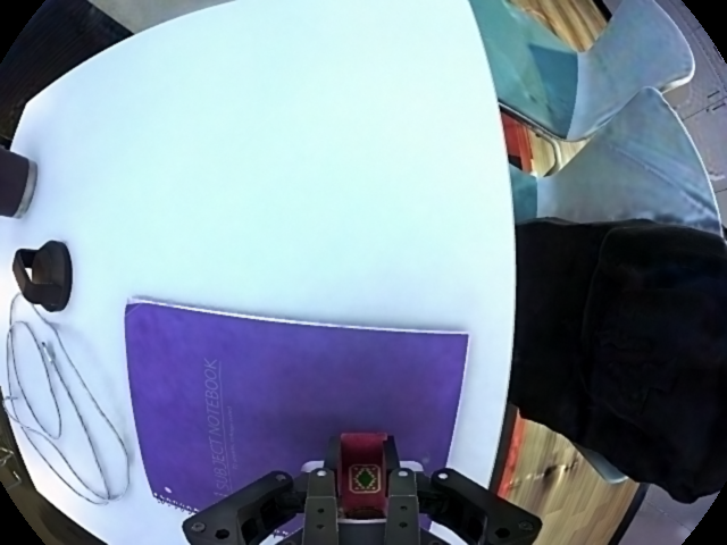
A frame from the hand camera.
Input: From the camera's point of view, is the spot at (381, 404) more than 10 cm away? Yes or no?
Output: yes
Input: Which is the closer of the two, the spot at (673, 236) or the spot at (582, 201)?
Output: the spot at (673, 236)
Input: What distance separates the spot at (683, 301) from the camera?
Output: 13.3 cm
